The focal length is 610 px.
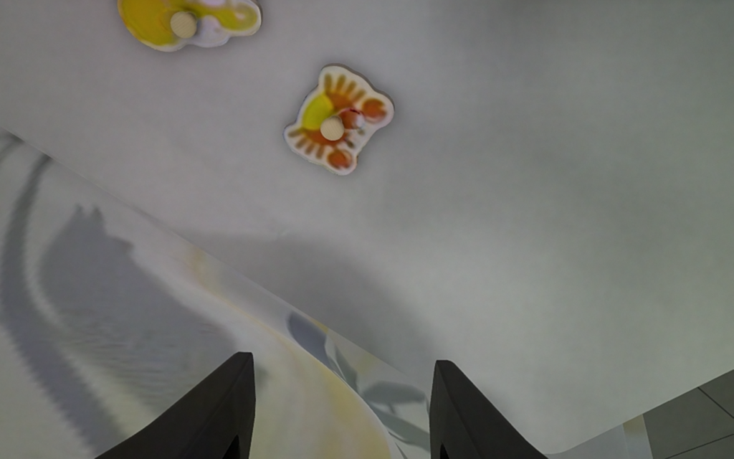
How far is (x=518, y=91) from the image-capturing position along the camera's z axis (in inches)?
11.58

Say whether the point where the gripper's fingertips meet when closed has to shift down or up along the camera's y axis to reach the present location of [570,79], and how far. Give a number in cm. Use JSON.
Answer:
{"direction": "up", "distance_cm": 9.9}

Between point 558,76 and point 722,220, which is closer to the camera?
point 558,76

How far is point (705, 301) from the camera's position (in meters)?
0.36

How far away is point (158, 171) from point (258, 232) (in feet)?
0.22

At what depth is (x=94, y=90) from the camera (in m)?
0.33

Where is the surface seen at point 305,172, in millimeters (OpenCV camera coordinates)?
(-34, -32, 343)

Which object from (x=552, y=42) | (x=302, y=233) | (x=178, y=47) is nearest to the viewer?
(x=552, y=42)

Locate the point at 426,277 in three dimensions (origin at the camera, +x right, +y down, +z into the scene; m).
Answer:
(0.037, 0.030, 0.377)

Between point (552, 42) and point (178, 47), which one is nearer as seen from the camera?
point (552, 42)

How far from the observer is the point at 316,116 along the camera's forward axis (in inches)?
12.41

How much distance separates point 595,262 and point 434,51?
6.13 inches

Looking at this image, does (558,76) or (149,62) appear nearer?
(558,76)

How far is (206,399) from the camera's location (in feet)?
0.29

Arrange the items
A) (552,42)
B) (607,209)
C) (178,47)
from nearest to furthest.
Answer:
(552,42) → (178,47) → (607,209)

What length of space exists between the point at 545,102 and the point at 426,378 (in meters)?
0.22

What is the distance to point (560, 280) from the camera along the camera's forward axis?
0.36 m

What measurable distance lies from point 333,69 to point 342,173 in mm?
60

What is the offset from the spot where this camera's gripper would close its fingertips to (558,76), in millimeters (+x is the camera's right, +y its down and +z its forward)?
(94, -101, 173)

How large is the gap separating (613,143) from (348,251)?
6.38 inches

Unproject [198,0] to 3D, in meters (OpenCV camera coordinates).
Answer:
(-0.079, -0.108, 0.287)

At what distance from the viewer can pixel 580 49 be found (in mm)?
278

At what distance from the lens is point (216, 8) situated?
0.944ft

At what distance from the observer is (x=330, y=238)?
1.213ft

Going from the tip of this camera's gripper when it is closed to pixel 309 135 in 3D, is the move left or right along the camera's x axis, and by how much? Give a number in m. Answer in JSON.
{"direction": "left", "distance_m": 0.026}

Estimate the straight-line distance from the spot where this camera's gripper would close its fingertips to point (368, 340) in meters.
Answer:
0.31

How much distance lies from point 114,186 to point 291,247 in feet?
0.37
